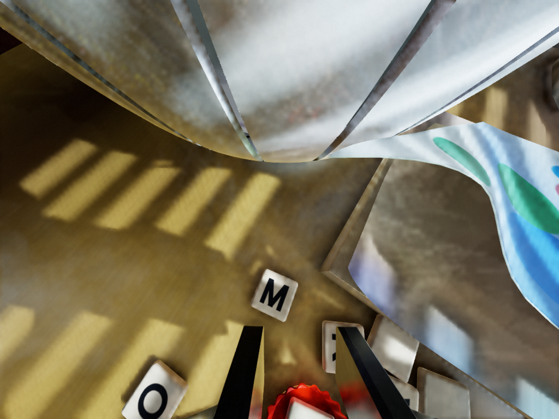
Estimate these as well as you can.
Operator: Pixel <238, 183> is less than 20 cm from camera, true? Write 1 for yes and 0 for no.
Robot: 1
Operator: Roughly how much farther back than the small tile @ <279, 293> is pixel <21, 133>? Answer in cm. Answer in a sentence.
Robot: Compared with the small tile @ <279, 293>, pixel <21, 133> is farther from the lens by 4.2 cm.
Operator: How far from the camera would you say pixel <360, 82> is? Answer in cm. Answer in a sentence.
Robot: The range from the camera to pixel <360, 82> is 2.7 cm.
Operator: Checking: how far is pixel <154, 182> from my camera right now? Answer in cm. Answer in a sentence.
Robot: The range from the camera to pixel <154, 182> is 11.0 cm.
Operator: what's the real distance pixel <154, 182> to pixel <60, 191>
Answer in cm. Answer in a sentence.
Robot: Measured in 3D, the distance from pixel <154, 182> to pixel <60, 191> is 5.8 cm.
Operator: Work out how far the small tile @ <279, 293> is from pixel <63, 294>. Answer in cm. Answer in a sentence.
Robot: The segment joining the small tile @ <279, 293> and pixel <63, 294> has a length of 11.1 cm.
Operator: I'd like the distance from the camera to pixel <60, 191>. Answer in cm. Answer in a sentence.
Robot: The camera sees pixel <60, 191> at a depth of 10.7 cm.
